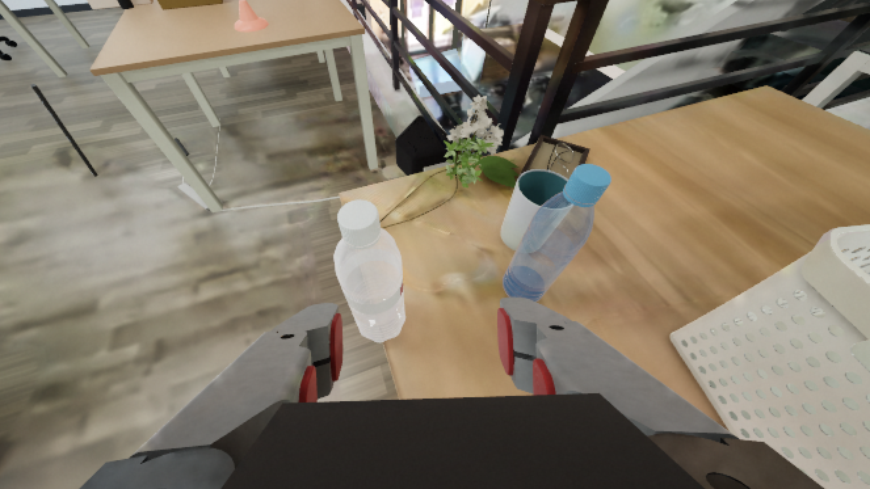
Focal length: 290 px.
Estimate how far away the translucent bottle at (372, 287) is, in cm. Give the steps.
Real size ≈ 5.8 cm
Edges: (345, 295), (402, 279)
Size in pixels = √((402 - 345)² + (295 - 279)²) = 59 px
Depth = focal length × real size / size in pixels = 290 × 5.8 / 59 = 28.5 cm
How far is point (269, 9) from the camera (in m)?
1.30
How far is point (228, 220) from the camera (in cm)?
148.3
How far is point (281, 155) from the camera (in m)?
1.81
